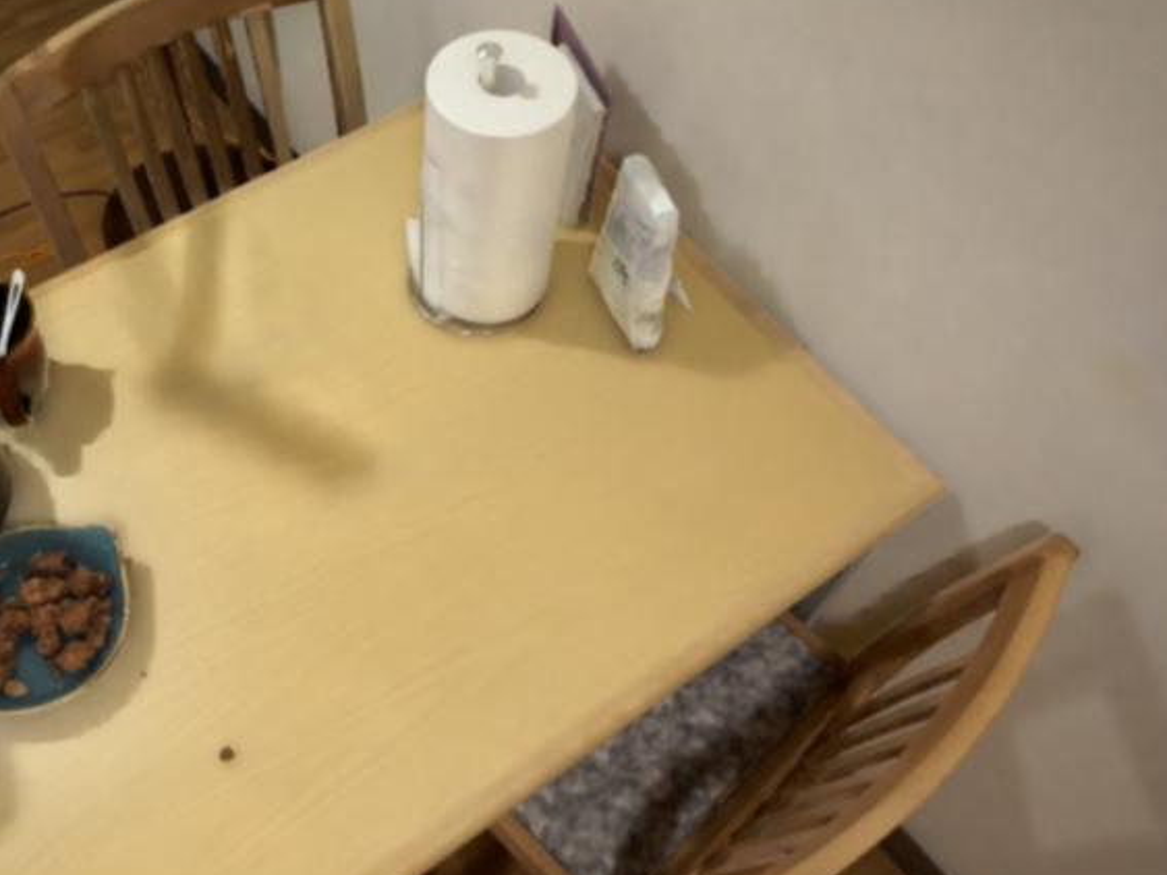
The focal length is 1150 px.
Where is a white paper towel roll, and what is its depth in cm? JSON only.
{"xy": [496, 195], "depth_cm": 106.9}
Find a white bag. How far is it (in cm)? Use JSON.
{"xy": [629, 270], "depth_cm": 116.8}
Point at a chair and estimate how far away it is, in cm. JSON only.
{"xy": [614, 788], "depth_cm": 132.1}
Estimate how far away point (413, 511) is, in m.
1.134
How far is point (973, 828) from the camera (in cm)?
148.0
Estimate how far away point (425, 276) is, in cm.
122.6
